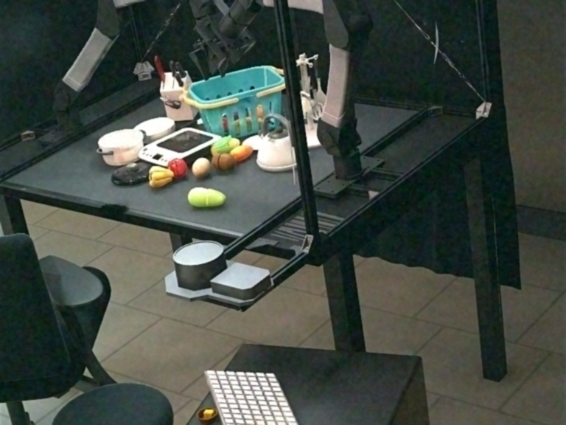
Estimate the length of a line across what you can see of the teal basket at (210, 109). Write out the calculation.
True span ≈ 22.1 cm
Opposite edges: (199, 114), (281, 92)
Apparent span = √((281 - 199)² + (114 - 92)²) = 85 px
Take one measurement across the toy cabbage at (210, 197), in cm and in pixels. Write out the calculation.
True span ≈ 8.6 cm
Opposite edges: (188, 197), (225, 197)
Apparent span = 225 - 188 = 37 px
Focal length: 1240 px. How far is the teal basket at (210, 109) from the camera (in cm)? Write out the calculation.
Depth = focal length · true span / apparent span = 1240 · 22.1 / 85 = 322.4 cm
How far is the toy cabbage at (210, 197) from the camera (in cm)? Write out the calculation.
Depth = focal length · true span / apparent span = 1240 · 8.6 / 37 = 288.2 cm
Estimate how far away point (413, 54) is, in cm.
316.0
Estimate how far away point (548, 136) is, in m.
3.920
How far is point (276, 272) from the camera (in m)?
2.481
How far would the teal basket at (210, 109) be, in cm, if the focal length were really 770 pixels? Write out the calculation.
Depth = focal length · true span / apparent span = 770 · 22.1 / 85 = 200.2 cm
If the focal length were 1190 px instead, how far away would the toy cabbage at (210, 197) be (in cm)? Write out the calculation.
Depth = focal length · true span / apparent span = 1190 · 8.6 / 37 = 276.6 cm
